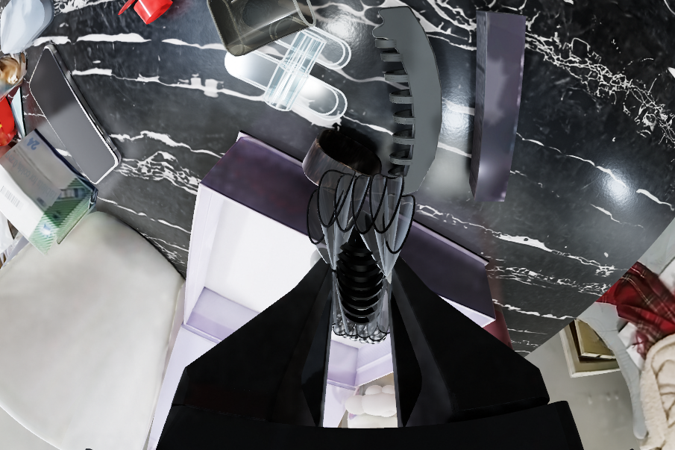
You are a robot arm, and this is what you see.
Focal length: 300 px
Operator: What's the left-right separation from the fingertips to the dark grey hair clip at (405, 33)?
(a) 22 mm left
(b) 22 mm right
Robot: b
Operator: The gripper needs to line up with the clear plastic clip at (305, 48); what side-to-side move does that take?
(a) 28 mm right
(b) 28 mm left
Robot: b
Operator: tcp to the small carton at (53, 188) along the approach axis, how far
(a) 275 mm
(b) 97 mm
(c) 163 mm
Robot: b
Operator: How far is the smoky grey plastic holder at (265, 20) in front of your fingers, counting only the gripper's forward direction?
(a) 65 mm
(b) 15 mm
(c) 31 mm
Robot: a
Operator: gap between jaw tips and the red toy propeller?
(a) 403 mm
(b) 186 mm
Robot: b
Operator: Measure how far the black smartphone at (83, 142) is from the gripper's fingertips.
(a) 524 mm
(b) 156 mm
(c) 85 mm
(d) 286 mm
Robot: d
